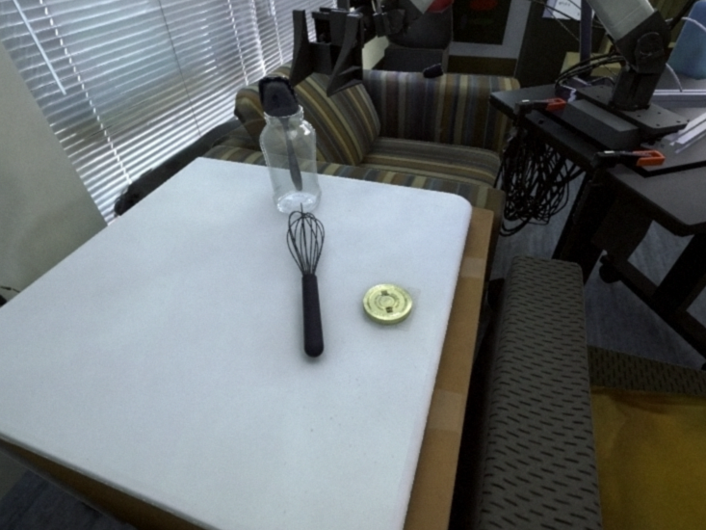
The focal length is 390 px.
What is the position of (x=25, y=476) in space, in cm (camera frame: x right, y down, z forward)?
(-87.2, 56.3, 104.4)

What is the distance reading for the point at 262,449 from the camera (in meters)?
0.394

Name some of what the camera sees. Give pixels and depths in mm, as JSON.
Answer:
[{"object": "whisk", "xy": [311, 344], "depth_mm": 457}, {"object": "gold jar lid", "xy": [378, 299], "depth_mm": 523}, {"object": "clear jar", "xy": [296, 186], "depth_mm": 649}]

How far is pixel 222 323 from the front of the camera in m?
0.517

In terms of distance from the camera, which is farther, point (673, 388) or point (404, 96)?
point (404, 96)

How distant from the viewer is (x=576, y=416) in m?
0.456

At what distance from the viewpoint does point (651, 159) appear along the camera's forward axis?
2.031 feet

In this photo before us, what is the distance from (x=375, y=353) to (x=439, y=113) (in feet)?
3.745

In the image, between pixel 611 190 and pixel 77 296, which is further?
pixel 611 190

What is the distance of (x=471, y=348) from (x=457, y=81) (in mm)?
1129

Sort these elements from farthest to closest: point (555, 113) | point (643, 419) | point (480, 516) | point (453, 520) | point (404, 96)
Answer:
point (404, 96)
point (555, 113)
point (453, 520)
point (643, 419)
point (480, 516)

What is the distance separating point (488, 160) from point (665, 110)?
24.60 inches

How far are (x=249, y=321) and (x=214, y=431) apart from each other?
14.7 centimetres

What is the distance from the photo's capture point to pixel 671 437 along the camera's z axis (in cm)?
52.6

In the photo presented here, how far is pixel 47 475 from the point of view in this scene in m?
0.676

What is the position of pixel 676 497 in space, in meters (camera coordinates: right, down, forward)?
(0.393, 0.282, 0.471)

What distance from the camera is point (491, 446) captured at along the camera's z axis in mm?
440

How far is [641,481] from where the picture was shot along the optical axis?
1.630 ft
